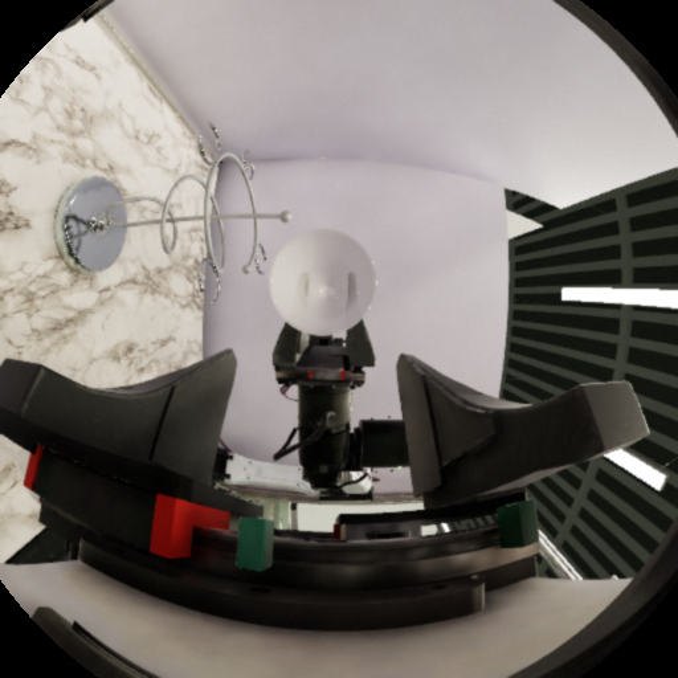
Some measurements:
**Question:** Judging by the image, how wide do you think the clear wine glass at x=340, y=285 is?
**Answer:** ~5.4 centimetres

